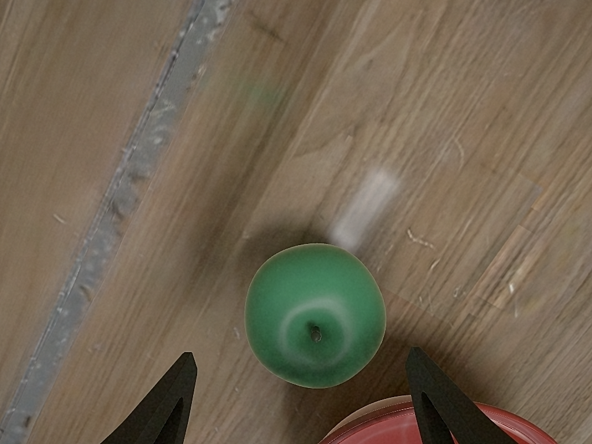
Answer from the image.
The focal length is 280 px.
<question>50 mm — is the green apple at (325, 303) closer than that to the camera?</question>
<answer>no</answer>
<question>please estimate depth for the point at (387, 79)
Tell me briefly.</question>
<answer>Roughly 161 mm from the viewpoint.</answer>
<question>Relative to the camera, is the point at (533, 39) nearer than the point at (57, 344)?</question>
<answer>yes</answer>
<question>More than 380 mm between the camera and the point at (120, 133)?</question>
<answer>no</answer>
<question>What's the camera depth reading for the point at (95, 114)? Tell me briefly.</question>
<answer>Looks like 165 mm.</answer>
